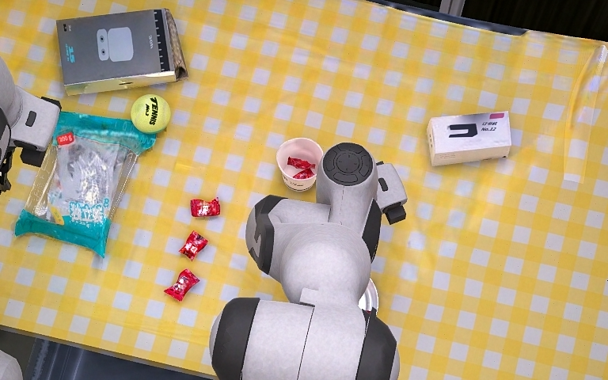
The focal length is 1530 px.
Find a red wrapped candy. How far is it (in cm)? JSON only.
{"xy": [180, 286], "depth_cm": 246.3}
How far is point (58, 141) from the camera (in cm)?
253.3
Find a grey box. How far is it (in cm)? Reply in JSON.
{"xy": [116, 46], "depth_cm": 256.7}
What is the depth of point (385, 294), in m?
2.48
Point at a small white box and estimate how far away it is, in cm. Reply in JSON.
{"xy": [473, 131], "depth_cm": 252.6}
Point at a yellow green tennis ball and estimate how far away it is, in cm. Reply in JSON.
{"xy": [151, 112], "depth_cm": 250.9}
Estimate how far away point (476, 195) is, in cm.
254.5
